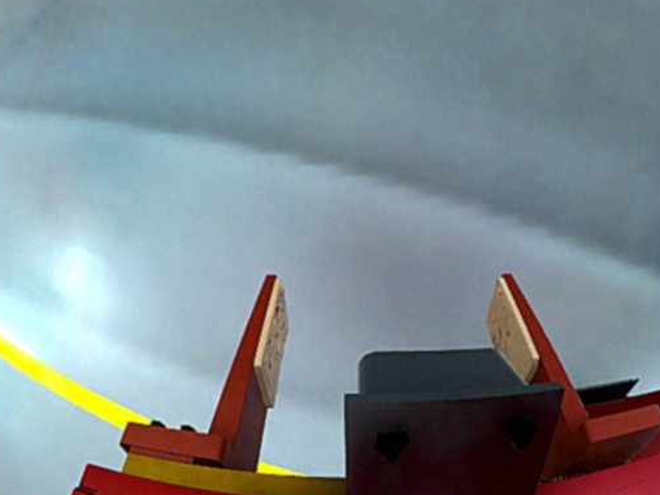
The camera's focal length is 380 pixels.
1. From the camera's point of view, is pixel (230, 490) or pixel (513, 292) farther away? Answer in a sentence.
Comparing pixel (230, 490) and pixel (513, 292), the more distant object is pixel (513, 292).
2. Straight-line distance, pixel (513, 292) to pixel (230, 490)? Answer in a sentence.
The actual distance between pixel (513, 292) and pixel (230, 490) is close to 10 centimeters.
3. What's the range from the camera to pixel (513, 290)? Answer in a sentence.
The z-distance from the camera to pixel (513, 290) is 12 centimeters.
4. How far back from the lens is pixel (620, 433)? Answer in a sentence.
The camera is separated from pixel (620, 433) by 6 centimeters.
